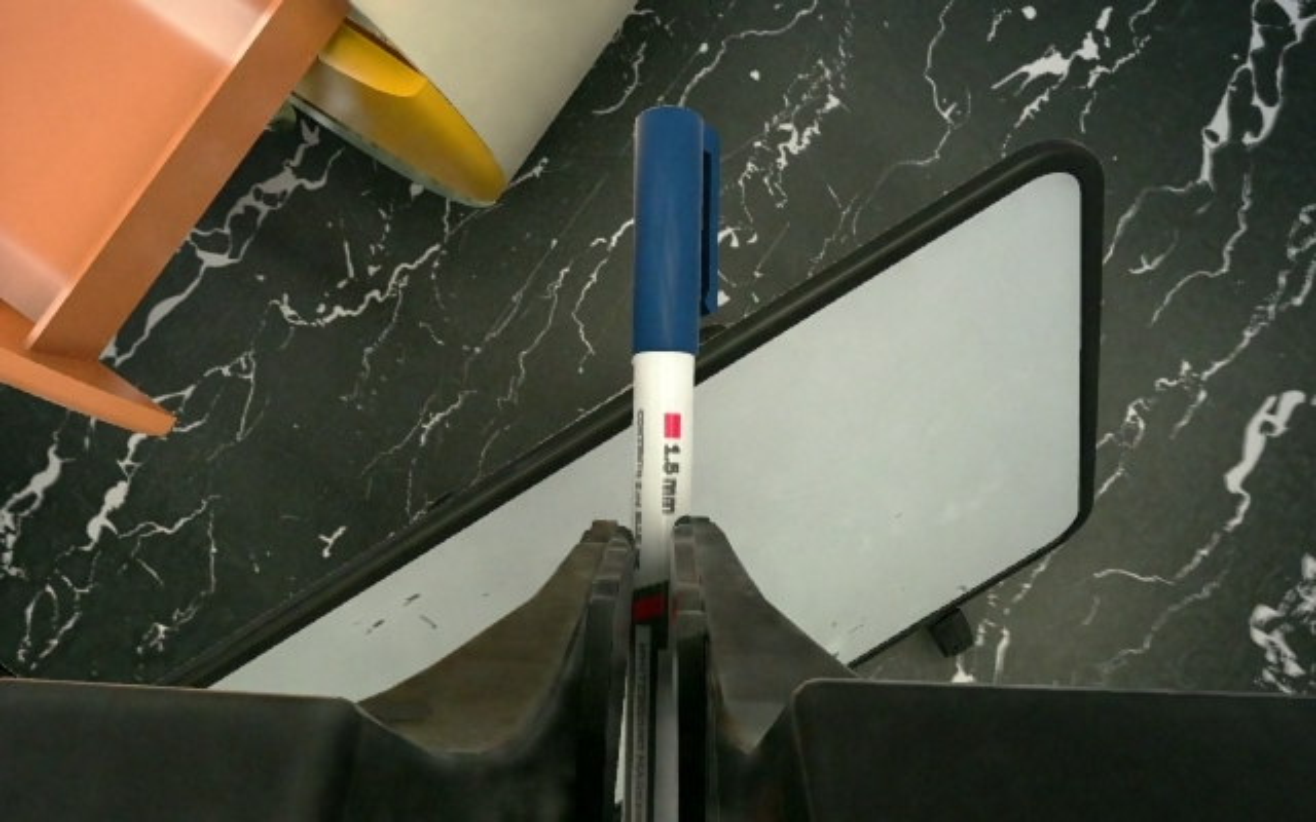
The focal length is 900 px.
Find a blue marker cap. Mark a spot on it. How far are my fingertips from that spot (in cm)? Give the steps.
Where the fingertips would meet: at (659, 510), depth ≈ 13.9 cm
Blue marker cap: at (675, 270), depth ≈ 14.5 cm
Forward = object depth - fingertip depth = 14.5 - 13.9 = 0.6 cm
Right of the fingertips ≈ 0.3 cm
Down from the fingertips ≈ -3.8 cm
Distance = sqrt(forward^2 + right^2 + down^2) = sqrt(0.6^2 + 0.3^2 + (-3.8)^2) = 3.9 cm
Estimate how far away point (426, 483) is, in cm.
40.5
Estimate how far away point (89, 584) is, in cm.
40.7
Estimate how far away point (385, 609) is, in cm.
22.2
